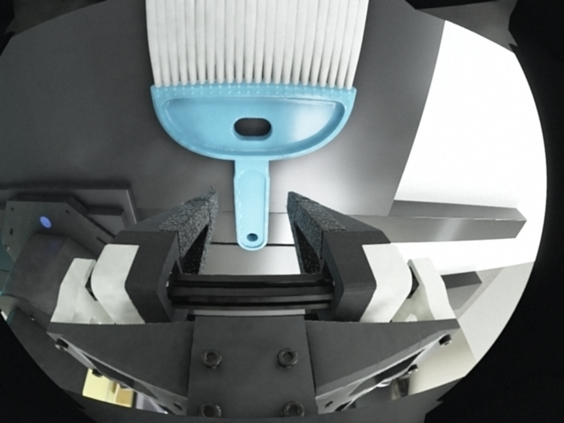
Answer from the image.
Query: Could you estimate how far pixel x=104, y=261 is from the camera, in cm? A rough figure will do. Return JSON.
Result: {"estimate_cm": 8}
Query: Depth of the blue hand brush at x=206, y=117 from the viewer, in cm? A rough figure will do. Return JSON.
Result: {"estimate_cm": 15}
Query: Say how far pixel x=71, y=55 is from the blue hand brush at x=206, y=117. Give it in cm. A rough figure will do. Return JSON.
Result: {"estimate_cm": 11}
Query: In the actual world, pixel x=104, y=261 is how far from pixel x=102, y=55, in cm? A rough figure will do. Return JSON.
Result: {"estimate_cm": 14}
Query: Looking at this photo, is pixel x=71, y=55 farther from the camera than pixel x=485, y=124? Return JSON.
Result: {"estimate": false}
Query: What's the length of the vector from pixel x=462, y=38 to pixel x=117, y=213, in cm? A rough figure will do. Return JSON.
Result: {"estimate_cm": 32}
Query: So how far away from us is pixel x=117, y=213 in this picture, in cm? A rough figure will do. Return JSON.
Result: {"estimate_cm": 19}
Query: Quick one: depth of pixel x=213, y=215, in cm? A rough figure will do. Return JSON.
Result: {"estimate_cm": 16}
